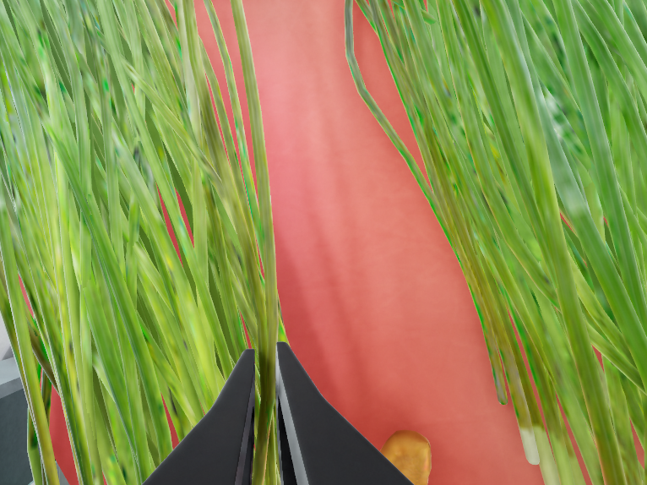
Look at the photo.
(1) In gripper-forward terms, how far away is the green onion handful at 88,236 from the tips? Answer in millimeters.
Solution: The green onion handful at 88,236 is 35 millimeters ahead.
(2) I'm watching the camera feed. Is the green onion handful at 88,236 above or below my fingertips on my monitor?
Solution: In the image, the green onion handful at 88,236 is above the fingertips.
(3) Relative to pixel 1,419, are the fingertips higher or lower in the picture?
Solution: The fingertips are higher in the picture.
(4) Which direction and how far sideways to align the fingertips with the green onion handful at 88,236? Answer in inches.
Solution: Roughly 2.5 inches to the left for the green onion handful at 88,236.
